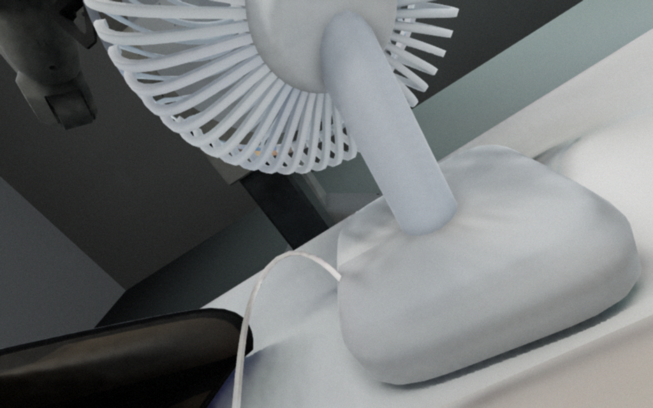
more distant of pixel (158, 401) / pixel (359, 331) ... pixel (158, 401)
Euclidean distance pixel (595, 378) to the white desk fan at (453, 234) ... 5.5 cm
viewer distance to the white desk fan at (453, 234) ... 12.0 cm
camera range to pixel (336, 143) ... 15.7 cm
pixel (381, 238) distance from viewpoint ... 14.7 cm
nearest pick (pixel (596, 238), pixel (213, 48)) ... pixel (596, 238)
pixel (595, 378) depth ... 8.6 cm
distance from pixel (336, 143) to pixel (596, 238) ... 10.6 cm
